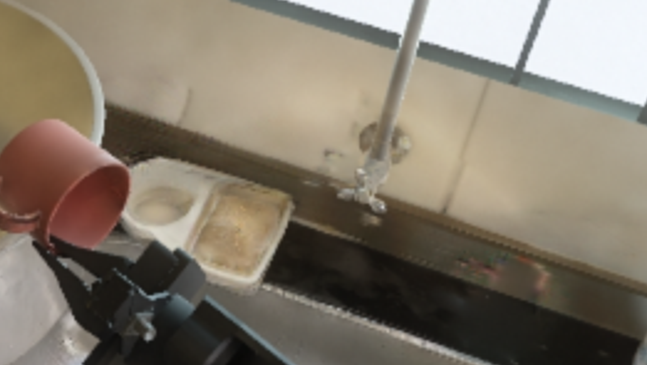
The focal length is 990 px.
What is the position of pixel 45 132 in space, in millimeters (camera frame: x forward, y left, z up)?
(655, 188, 33)

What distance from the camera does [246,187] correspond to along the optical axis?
1057 mm

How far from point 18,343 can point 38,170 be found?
0.252 meters

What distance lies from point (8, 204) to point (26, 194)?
2.1 centimetres

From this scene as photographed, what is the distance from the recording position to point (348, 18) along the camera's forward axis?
37.76 inches

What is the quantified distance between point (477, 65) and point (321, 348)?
0.328m

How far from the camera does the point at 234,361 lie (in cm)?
61.3

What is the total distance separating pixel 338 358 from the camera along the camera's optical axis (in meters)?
1.028

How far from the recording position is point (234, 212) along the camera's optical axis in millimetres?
1040

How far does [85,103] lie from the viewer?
905 mm

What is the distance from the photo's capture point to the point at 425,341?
99.0cm

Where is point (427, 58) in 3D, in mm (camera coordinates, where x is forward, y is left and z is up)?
(932, -96, 116)

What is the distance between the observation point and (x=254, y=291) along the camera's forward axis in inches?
38.79

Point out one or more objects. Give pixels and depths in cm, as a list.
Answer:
- tan soap bar [239,219]: 103.2 cm
- pink mug [40,194]: 63.2 cm
- white soap holder [149,214]: 104.0 cm
